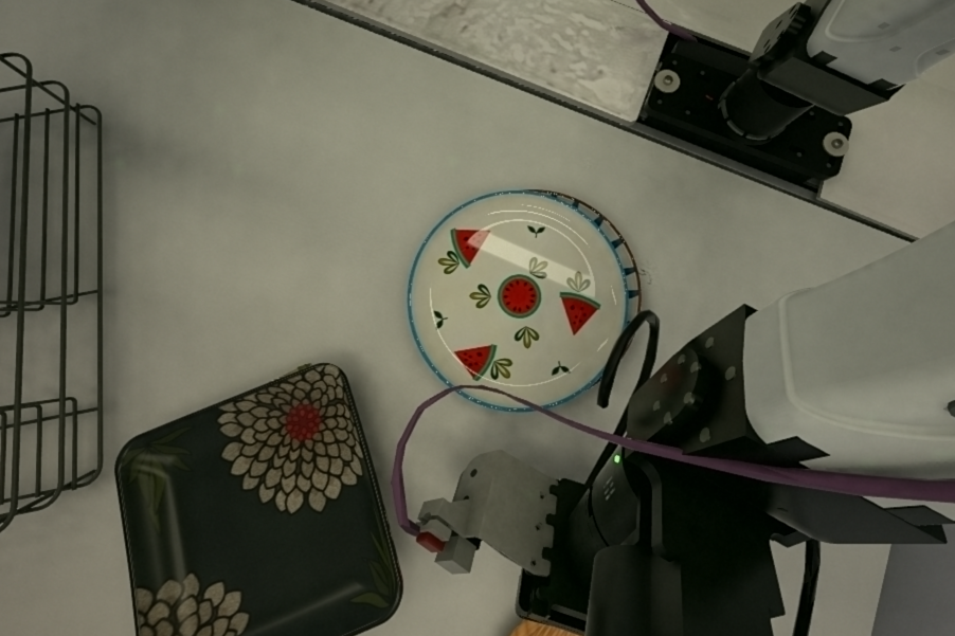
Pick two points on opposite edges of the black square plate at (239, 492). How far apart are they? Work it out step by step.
True size ≈ 19.9 cm
Opposite edges: (127, 563), (382, 493)
Apparent size = √((382 - 127)² + (563 - 493)²) = 264 px
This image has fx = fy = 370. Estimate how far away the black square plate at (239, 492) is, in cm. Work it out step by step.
Distance = focal length · true size / apparent size = 370 · 19.9 / 264 = 27.9 cm
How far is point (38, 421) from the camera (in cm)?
32.0
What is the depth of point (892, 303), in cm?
9.8
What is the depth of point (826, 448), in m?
0.104
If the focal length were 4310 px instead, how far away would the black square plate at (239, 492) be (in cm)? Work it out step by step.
Distance = focal length · true size / apparent size = 4310 · 19.9 / 264 = 324.9 cm
